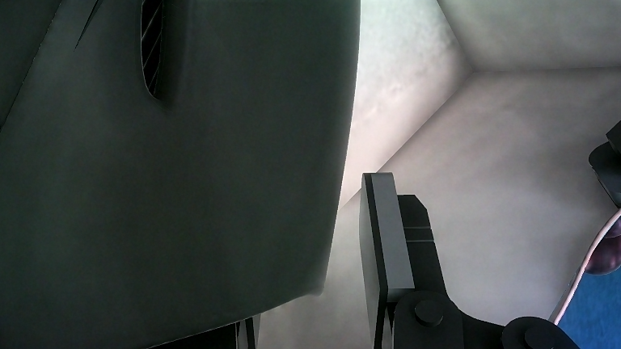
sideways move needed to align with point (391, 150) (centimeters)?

2.9 centimeters to the right

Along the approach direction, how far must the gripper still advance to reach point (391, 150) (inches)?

3.1 inches

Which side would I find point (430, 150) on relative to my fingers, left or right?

right

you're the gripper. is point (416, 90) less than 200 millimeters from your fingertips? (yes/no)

yes

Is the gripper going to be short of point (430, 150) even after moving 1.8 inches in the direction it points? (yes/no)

yes

